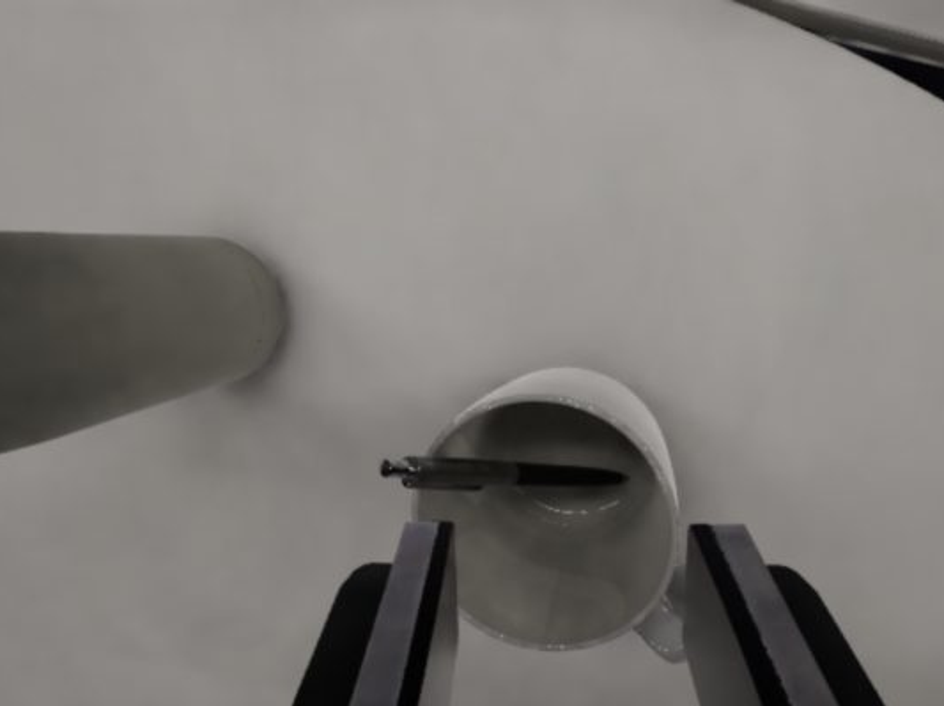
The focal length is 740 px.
In this image, the depth of the spot at pixel 80,137 is roughly 363 millimeters.
Straight-line range from the fingertips to the grey ballpoint pen: 135 millimeters.
The lateral shift required before the jaws line up with the spot at pixel 80,137 is 226 millimeters left.
The distance separating the grey bottle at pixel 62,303 from the fingertips is 192 millimeters.
In this image, the depth of the spot at pixel 881,7 is roughly 303 millimeters.
Compared with the jaws, the spot at pixel 881,7 is off to the right.
